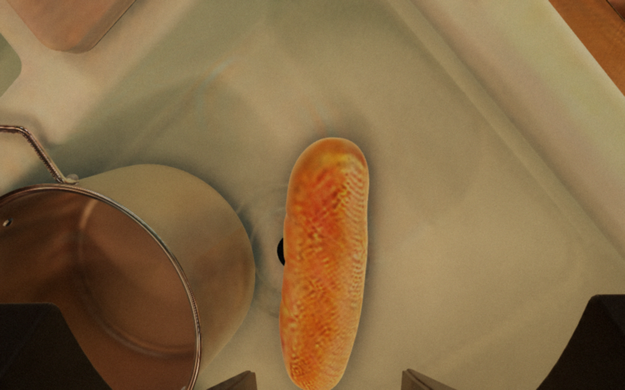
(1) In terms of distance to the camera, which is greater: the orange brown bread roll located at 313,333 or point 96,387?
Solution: the orange brown bread roll located at 313,333
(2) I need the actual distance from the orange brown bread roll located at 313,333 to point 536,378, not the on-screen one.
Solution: 7.9 cm
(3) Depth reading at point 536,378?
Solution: 18.4 cm
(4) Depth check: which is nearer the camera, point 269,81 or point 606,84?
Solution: point 606,84
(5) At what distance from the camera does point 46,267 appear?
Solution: 24.3 cm
